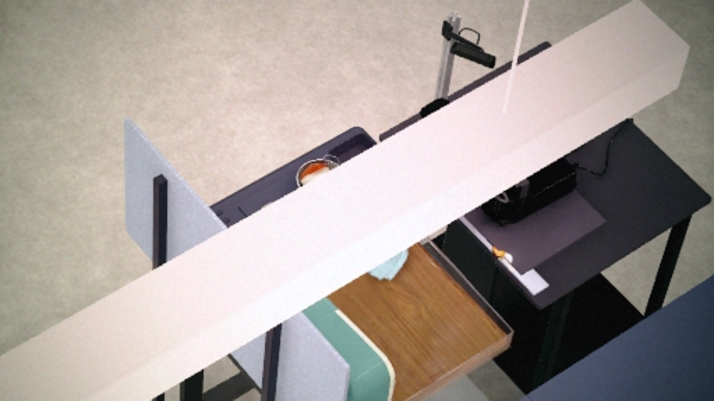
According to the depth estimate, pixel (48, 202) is 530 centimeters from the camera.
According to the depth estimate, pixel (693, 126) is 561 centimeters from the camera.
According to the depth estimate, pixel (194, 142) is 545 centimeters from the camera.
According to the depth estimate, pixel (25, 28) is 563 centimeters from the camera.
